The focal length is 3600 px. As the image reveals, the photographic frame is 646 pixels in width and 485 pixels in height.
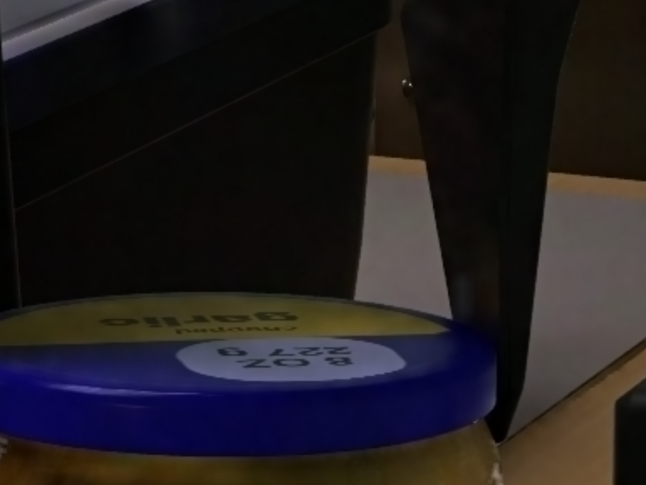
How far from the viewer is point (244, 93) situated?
1.16 meters

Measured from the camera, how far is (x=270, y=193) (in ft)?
3.97

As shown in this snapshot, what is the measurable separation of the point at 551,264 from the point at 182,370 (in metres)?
1.17

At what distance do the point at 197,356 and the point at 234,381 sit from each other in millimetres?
15

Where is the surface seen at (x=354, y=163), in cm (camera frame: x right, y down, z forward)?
(1.1, -2.8, 128.2)

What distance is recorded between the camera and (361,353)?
415 mm

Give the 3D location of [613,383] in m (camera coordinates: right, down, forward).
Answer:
(0.114, 0.055, 1.408)

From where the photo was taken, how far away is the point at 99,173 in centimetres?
107.9

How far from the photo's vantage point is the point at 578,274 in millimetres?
1553

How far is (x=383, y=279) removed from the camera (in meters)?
1.55

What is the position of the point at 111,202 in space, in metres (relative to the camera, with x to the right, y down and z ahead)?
(-0.064, -0.012, 1.090)

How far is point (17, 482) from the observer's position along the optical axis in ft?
1.31

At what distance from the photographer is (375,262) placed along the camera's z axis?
1573mm

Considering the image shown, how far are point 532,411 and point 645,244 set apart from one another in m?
0.26

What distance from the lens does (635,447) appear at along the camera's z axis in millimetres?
1267
